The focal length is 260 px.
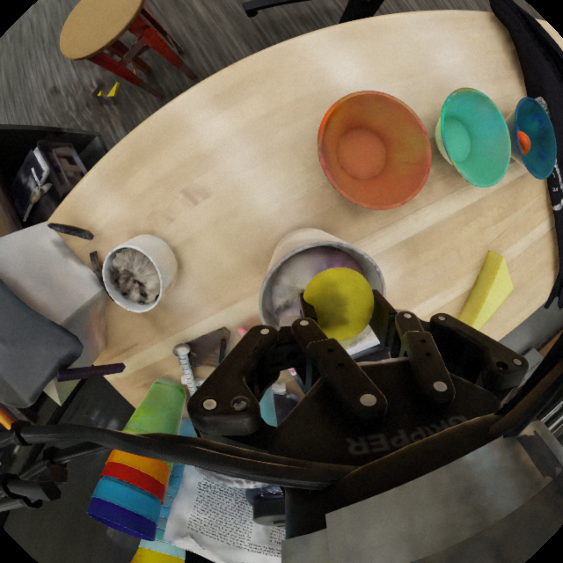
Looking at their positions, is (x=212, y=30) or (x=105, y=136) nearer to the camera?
(x=212, y=30)

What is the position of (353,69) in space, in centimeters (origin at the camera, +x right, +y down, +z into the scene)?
(8.4, -24.9, 21.9)

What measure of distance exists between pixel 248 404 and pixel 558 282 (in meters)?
0.663

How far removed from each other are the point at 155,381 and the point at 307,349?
1.257 feet

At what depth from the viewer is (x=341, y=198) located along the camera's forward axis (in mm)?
281

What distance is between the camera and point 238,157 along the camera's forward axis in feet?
0.856

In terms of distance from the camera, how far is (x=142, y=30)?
0.449 meters

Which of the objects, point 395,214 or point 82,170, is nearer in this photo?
point 395,214

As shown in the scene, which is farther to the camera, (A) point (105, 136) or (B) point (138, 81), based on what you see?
(A) point (105, 136)

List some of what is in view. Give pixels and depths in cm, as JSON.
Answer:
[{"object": "orange bowl", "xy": [376, 165], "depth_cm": 26.4}, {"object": "stool", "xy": [169, 47], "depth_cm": 62.3}, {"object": "yellow wedge block", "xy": [482, 296], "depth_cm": 30.4}, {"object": "green bowl", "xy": [464, 111], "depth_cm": 21.3}, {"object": "black rod", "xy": [69, 229], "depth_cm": 24.4}]

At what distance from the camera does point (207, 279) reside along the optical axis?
12.42 inches

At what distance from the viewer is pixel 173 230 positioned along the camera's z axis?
0.290 meters

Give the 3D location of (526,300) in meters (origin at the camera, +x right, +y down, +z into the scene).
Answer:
(0.493, 0.038, 0.348)

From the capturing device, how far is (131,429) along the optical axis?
0.262m

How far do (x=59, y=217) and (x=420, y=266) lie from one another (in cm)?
52.6

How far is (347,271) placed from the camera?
0.148 m

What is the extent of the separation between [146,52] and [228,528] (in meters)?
1.847

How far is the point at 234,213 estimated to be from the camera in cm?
28.5
